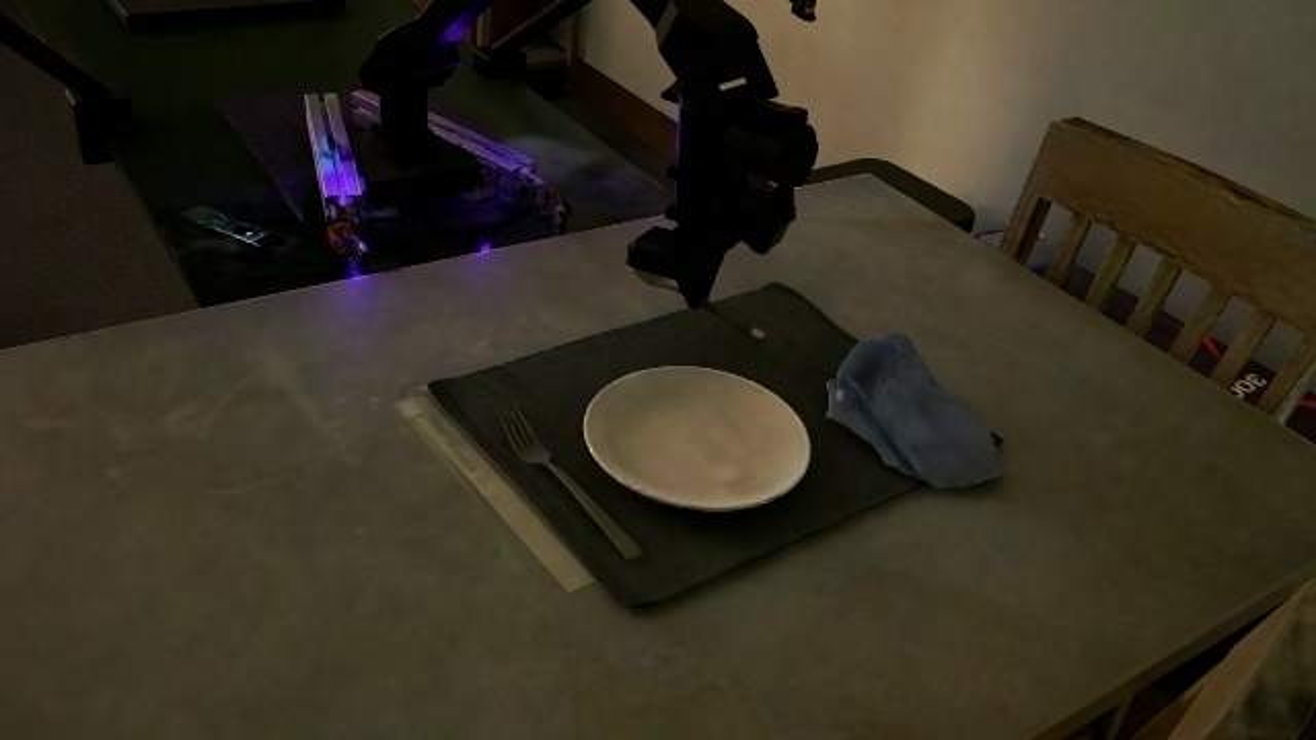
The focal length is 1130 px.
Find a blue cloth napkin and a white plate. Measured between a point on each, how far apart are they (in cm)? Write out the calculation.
Blue cloth napkin: at (893, 422), depth ≈ 101.9 cm
White plate: at (673, 414), depth ≈ 102.0 cm
Gap in the image plane ≈ 19.9 cm
Depth gap = 102.0 − 101.9 = 0.1 cm
Total distance = √(gap in the image plane² + depth gap²) = √(19.9² + 0.1²) = 19.9 cm
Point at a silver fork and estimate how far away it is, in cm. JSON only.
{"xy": [617, 535], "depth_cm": 88.5}
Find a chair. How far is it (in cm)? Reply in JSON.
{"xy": [1195, 223], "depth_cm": 129.4}
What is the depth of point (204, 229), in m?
1.274
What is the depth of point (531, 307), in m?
1.165
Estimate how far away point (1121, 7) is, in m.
2.077
